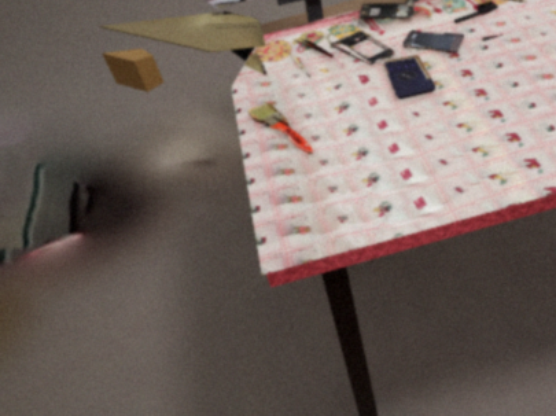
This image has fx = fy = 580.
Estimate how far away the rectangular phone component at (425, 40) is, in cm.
147.1
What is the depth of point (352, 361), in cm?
139.2
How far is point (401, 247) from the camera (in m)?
1.071
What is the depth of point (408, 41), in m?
1.481
